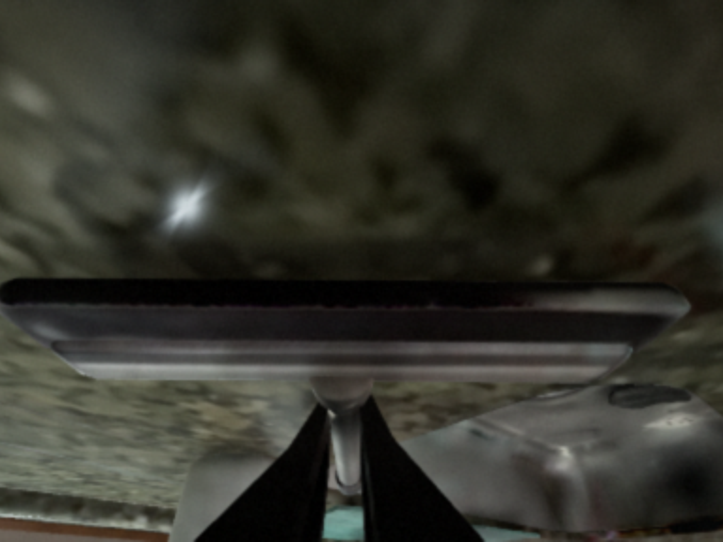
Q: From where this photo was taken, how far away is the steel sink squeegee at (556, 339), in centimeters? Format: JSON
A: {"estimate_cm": 9}
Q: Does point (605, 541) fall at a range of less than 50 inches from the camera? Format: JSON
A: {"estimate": true}
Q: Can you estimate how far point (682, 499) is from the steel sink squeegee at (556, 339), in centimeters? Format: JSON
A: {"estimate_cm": 65}
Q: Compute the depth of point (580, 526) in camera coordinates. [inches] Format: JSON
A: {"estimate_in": 23}
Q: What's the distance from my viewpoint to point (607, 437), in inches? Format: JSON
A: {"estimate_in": 22}
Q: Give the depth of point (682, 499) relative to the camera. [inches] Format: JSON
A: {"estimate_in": 20}
